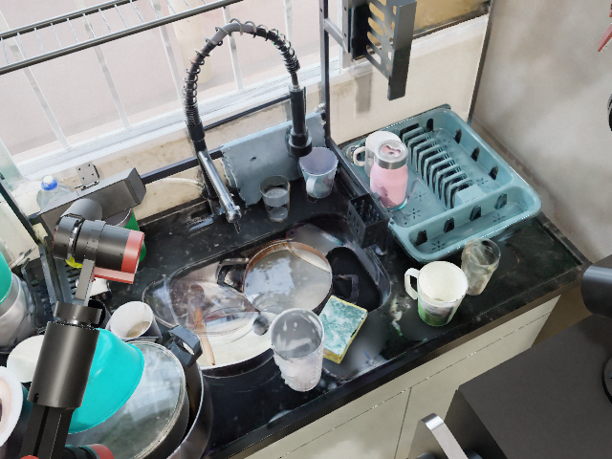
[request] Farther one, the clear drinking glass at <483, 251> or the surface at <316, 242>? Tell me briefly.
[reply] I'd go with the surface at <316, 242>.
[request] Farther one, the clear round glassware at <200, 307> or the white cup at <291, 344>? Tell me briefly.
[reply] I'd go with the clear round glassware.
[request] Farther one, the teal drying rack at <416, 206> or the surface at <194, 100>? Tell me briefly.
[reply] I'd go with the teal drying rack at <416, 206>.
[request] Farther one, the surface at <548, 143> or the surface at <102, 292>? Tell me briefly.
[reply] I'd go with the surface at <548, 143>.
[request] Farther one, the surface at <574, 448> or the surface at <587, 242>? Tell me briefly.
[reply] I'd go with the surface at <587, 242>.
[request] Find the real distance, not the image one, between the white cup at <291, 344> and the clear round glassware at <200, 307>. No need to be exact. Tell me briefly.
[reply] Around 0.26 meters.
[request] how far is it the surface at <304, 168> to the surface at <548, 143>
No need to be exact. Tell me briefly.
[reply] Best guess: 0.55 meters.
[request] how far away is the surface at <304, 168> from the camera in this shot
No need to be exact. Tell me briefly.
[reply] Somewhere near 1.29 meters.
